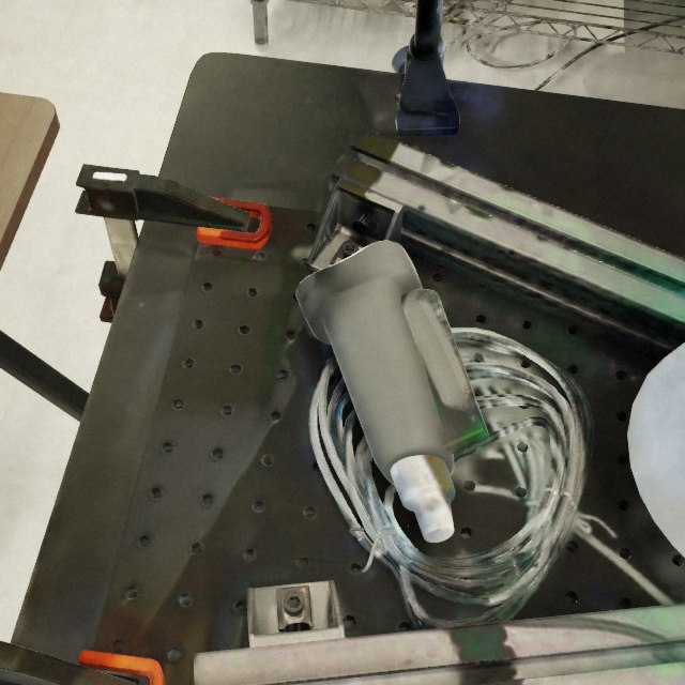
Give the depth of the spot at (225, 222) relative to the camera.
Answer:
58.7 cm
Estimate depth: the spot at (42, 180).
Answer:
166.3 cm
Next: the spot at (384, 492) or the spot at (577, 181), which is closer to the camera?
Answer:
the spot at (384, 492)
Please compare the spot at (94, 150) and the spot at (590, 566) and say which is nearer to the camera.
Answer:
the spot at (590, 566)
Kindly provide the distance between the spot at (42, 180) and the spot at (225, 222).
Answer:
116.6 cm
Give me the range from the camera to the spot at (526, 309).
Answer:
57.5 cm
